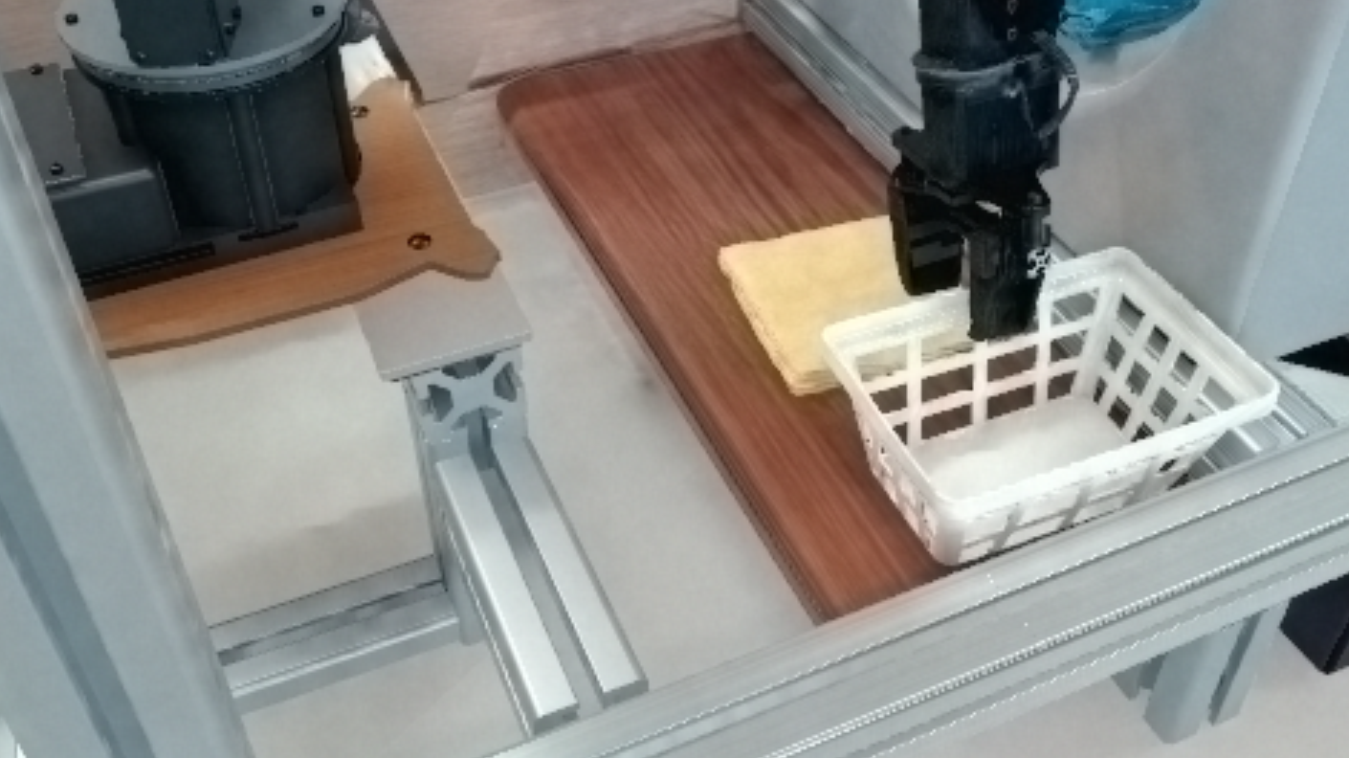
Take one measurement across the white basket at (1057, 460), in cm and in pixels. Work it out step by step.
Actual span ≈ 14.8 cm
Edges: (867, 454), (1222, 331)
Apparent span = √((1222 − 867)² + (454 − 331)²) = 376 px
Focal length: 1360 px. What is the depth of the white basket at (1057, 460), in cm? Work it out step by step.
Depth = focal length × actual span ÷ apparent span = 1360 × 14.8 ÷ 376 = 53.5 cm
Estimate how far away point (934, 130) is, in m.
0.519
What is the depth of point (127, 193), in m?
0.466
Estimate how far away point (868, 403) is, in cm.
50.3
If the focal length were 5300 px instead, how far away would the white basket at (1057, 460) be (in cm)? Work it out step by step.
Depth = focal length × actual span ÷ apparent span = 5300 × 14.8 ÷ 376 = 208.6 cm
